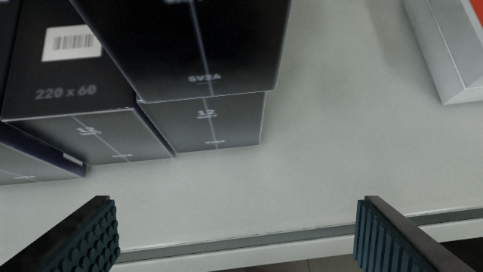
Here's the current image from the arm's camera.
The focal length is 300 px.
how far ahead along the gripper direction is point 259,137
No need to be exact.
About 0.13 m
how far ahead along the gripper direction is point 452,20
No need to be exact.
About 0.15 m
how far ahead along the gripper direction is point 229,107
No need to be exact.
About 0.07 m
Lateral shift needed to align the end effector with point 452,20? No need to be exact.
Right 0.18 m
Is point 259,137 right of the gripper or left of it?
Right
Along the gripper frame's vertical axis, how far is point 452,20 from where the gripper points? No need to be exact.
Up 0.09 m
